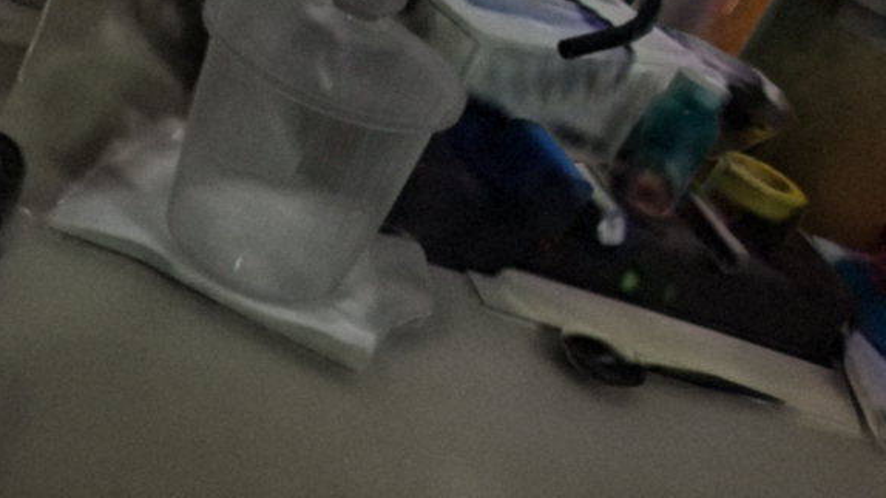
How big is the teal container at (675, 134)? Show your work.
True size ≈ 6.6 cm
Opposite edges: (632, 203), (708, 76)
Size in the image = √((708 − 632)² + (203 − 76)²) = 148 px
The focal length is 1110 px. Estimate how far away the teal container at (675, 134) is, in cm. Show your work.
Distance from the camera = focal length × true size ÷ size in the image = 1110 × 6.6 ÷ 148 = 49.5 cm
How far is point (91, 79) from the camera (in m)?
0.40
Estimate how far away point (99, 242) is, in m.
0.34
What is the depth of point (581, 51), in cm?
41.8
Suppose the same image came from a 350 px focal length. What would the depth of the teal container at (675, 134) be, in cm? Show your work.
Distance from the camera = focal length × true size ÷ size in the image = 350 × 6.6 ÷ 148 = 15.6 cm
